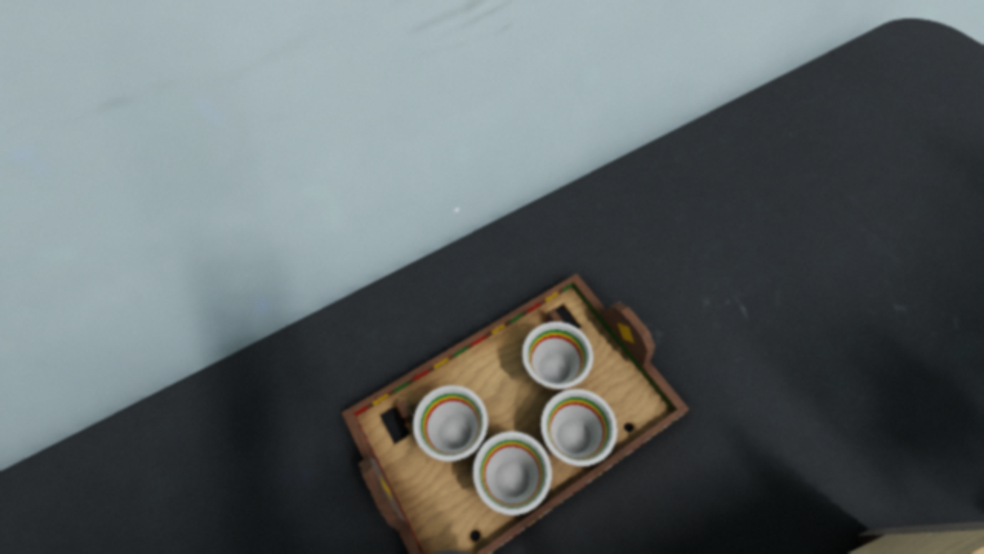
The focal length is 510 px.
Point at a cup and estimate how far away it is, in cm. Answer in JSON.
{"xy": [560, 345], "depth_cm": 30.6}
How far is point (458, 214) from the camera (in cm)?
38.0
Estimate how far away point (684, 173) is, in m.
0.394
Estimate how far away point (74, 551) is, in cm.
27.8
